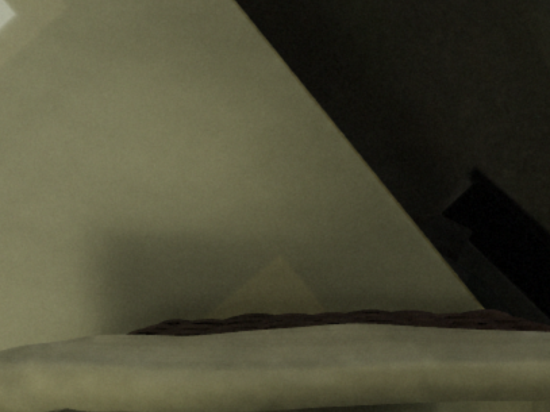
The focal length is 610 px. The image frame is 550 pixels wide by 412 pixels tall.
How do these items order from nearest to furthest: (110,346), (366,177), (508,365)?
(508,365)
(110,346)
(366,177)

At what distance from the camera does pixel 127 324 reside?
220 millimetres

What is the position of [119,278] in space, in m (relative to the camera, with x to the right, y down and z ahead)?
(-0.057, 0.027, 0.220)

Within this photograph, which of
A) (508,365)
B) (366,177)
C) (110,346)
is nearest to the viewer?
(508,365)

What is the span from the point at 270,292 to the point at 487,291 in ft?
1.29

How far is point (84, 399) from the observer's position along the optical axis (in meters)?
0.13

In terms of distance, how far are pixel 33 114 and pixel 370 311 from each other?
0.14 metres

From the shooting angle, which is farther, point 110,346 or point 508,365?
point 110,346

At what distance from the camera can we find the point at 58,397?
12.7cm

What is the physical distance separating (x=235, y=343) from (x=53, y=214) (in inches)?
4.07

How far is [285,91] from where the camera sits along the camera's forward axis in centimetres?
21.8

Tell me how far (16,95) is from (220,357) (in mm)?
137

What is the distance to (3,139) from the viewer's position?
0.22m

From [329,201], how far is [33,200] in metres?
0.11

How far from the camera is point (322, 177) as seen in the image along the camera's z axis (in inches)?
8.56

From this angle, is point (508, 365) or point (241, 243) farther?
point (241, 243)

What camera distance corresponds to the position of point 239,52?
21.9 cm

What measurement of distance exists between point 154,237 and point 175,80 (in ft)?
0.18

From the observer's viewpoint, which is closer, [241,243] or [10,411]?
[10,411]

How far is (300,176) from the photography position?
0.714 ft

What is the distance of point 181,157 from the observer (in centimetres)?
22.0

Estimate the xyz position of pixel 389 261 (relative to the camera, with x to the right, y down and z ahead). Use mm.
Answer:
(41, 20, 216)

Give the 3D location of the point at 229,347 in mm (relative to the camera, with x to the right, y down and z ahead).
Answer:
(-12, 36, 149)
